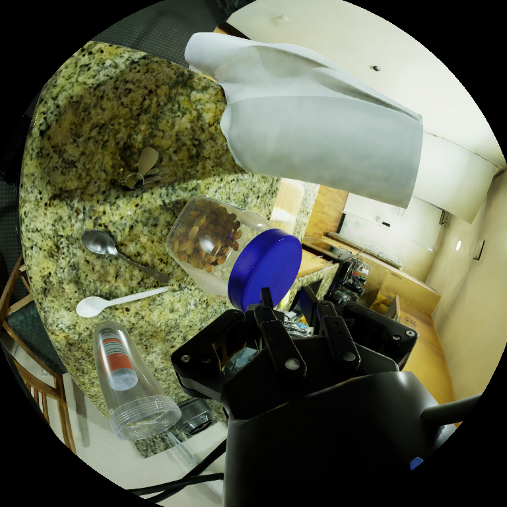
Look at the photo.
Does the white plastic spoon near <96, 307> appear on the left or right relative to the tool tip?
left
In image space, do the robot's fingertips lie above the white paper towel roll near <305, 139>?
no
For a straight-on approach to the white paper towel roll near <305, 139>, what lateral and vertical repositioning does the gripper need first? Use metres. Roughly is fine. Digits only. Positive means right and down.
[0.03, -0.17]
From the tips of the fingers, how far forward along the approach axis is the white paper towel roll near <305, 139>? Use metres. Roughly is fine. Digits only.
0.05
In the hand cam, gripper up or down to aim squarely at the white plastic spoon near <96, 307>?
down
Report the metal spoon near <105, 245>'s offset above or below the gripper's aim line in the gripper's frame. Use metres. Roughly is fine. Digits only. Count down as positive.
-0.04
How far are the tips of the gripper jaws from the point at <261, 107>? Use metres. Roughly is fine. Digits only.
0.24
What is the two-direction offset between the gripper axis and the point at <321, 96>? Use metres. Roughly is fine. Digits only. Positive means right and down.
[0.05, -0.21]
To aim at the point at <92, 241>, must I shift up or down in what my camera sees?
up
